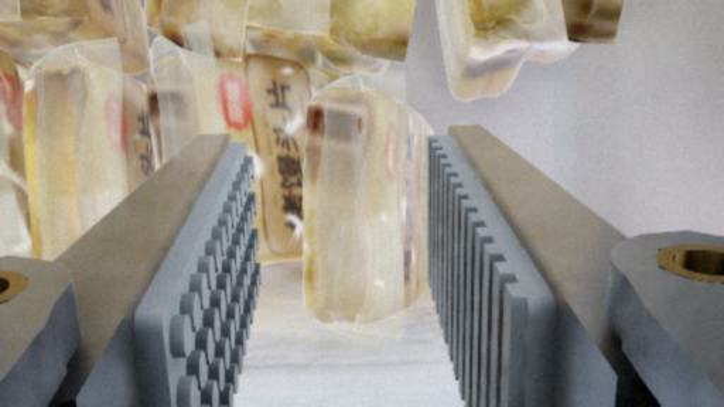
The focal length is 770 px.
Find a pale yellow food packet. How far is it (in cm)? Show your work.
Pixel: (365, 143)
Opposite edges: (362, 338), (370, 72)
Span in pixels = sqrt((370 - 362)^2 + (338 - 72)^2) = 266 px
True span ≈ 5.7 cm
Distance = focal length * true span / span in pixels = 770 * 5.7 / 266 = 16.5 cm
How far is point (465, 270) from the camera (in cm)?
7.7
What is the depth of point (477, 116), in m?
0.24
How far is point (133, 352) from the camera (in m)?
0.05
